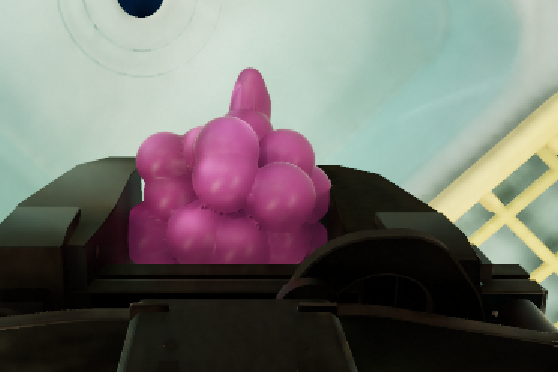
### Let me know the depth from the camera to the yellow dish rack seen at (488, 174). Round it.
about 19 centimetres

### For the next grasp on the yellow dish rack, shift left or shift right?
right

